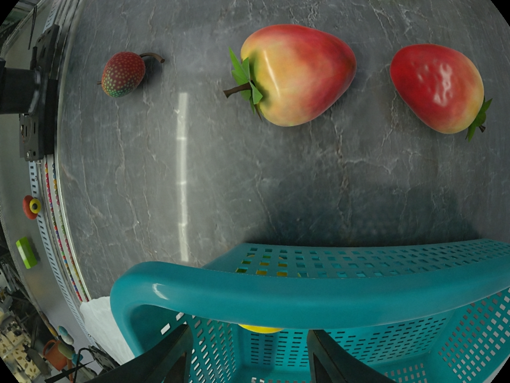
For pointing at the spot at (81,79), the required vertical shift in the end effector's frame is up.
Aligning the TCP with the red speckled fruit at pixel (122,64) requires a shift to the left.
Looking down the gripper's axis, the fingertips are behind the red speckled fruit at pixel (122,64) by 6 cm.
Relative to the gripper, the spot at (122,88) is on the left.
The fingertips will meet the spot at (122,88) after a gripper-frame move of 10 cm left, 15 cm up and 7 cm forward.
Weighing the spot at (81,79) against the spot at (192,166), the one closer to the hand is the spot at (192,166).
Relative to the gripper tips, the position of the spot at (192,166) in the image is higher.
